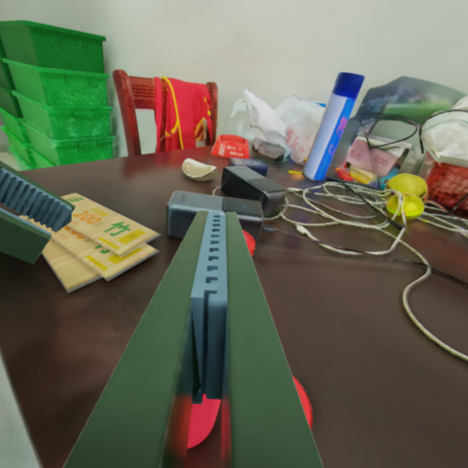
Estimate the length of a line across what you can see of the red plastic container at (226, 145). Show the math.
Actual size ~ 10.1 cm
Edges: (213, 145), (249, 147)
Size in the image = sqrt((249 - 213)**2 + (147 - 145)**2) = 36 px
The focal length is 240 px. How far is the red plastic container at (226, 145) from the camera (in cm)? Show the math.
Depth = focal length * actual size / size in the image = 240 * 10.1 / 36 = 67.3 cm
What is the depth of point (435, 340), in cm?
24.0
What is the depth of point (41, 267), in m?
0.26
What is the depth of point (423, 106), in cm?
56.8
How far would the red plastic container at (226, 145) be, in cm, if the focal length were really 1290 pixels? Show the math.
Depth = focal length * actual size / size in the image = 1290 * 10.1 / 36 = 361.9 cm
